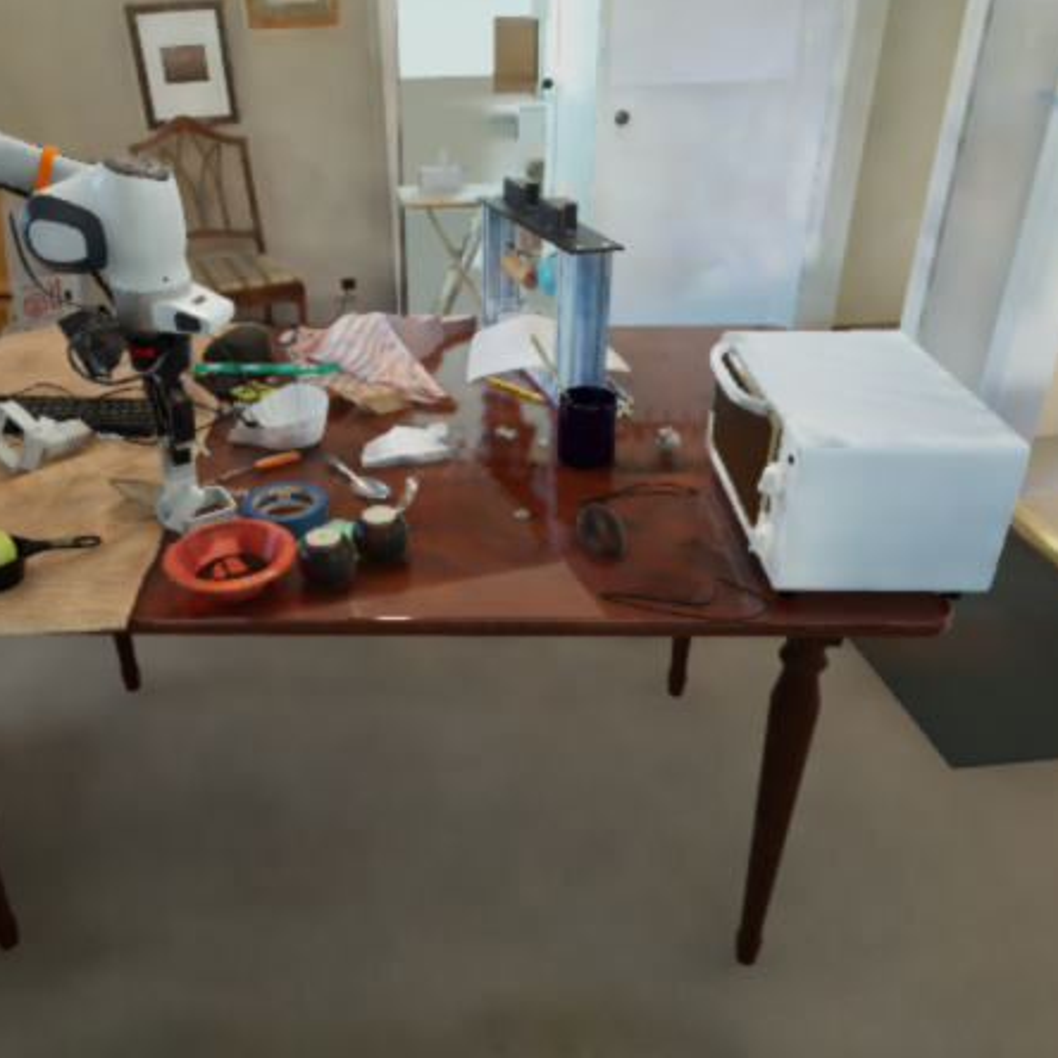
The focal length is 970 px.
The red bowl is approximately 149 mm in width.
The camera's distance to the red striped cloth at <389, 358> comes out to 1666 mm.
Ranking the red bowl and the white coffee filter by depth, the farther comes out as the white coffee filter.
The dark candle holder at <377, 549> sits 1143 mm from the camera.
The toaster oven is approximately 379 mm in width.
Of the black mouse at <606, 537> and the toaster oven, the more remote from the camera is the black mouse.
